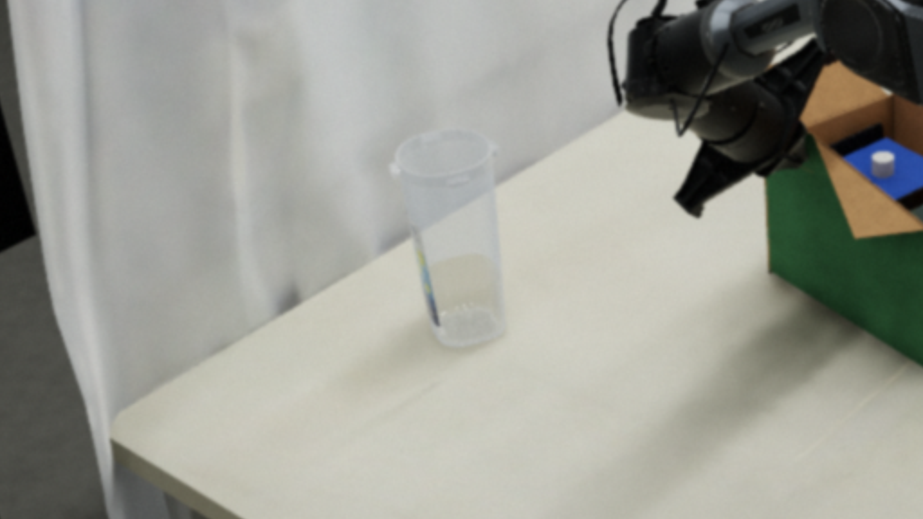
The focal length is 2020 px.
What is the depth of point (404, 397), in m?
1.66
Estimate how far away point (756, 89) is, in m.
1.49
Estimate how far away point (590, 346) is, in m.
1.70
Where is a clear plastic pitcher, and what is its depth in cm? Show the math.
Position in the image: (446, 179)
Endpoints: (443, 129), (452, 345)
Apparent span = √((452 − 443)² + (345 − 129)²) = 216 px
Actual span ≈ 18.2 cm
Distance = focal length × actual span ÷ apparent span = 2020 × 18.2 ÷ 216 = 170.2 cm
